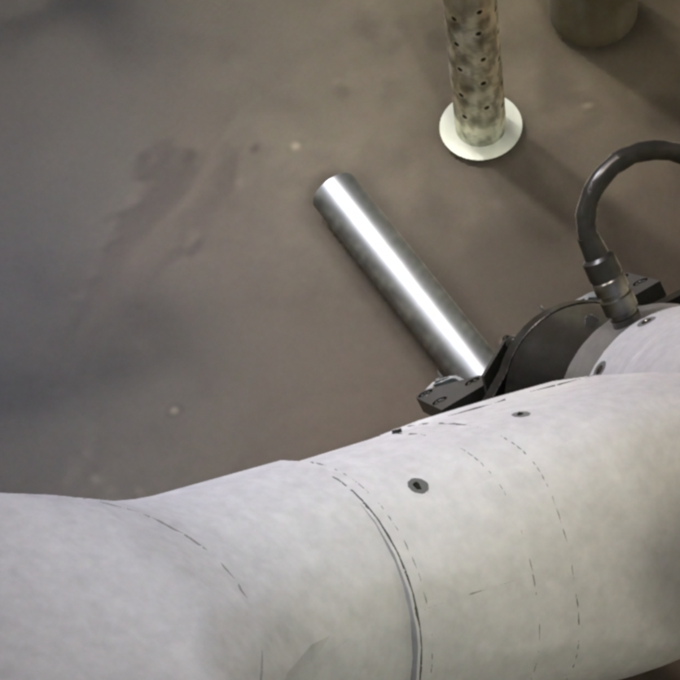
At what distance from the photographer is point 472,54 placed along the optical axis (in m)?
1.14

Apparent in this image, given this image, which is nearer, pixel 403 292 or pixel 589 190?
pixel 589 190

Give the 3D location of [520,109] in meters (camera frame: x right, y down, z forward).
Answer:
(0.082, -0.104, 1.209)

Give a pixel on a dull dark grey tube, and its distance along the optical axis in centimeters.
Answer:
(606, 3), 119.2 centimeters

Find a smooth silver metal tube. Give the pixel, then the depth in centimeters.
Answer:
(449,323), 112.9 centimeters

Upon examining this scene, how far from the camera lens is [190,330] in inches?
45.92

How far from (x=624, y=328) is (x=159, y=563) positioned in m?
0.31

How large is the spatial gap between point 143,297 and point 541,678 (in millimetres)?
481

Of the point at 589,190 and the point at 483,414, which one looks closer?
the point at 483,414

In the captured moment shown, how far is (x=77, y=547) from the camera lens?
2.087 feet

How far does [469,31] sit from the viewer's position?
1123 mm

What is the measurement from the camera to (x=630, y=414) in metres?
0.75

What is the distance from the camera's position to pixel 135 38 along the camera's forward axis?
1.25 metres

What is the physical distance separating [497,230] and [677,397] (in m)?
0.42

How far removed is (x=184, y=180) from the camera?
3.959 feet

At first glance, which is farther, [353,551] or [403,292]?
[403,292]

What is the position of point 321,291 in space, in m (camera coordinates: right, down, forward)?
(-0.008, -0.021, 1.170)

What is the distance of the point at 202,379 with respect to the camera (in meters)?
1.15

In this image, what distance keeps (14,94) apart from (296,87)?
0.13 m
